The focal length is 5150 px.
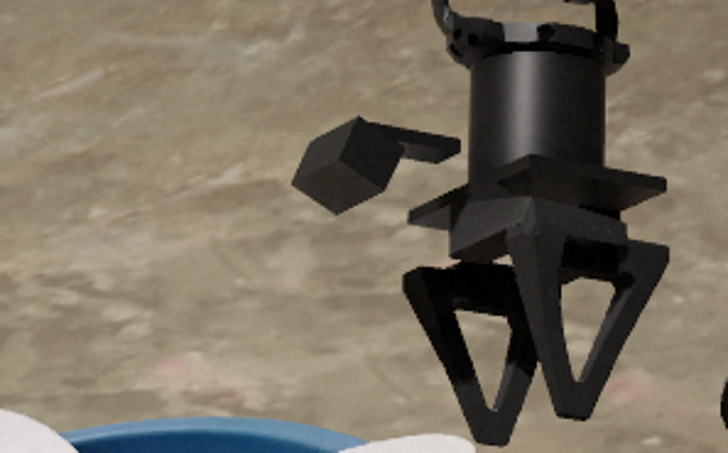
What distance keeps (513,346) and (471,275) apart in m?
0.04

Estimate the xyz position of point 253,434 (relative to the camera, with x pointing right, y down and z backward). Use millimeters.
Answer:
(-54, 102, -2508)

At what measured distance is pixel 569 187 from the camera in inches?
82.90

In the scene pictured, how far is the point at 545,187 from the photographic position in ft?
6.91

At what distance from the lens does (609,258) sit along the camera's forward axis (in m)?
2.10

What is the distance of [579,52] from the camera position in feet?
7.01

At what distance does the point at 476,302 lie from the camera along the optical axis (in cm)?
215.1

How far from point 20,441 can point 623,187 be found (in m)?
0.50

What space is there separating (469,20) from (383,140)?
79mm

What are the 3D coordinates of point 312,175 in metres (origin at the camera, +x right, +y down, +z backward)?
(-0.021, -0.021, -2.092)

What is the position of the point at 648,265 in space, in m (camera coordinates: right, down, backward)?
(0.116, 0.016, -2.096)

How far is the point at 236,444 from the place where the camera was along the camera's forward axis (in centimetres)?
251.2

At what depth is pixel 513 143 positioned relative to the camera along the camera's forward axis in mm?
2117

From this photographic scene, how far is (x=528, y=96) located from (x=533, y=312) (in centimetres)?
9.7

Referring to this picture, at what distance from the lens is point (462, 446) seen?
246.8cm

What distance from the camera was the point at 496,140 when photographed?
2.12m
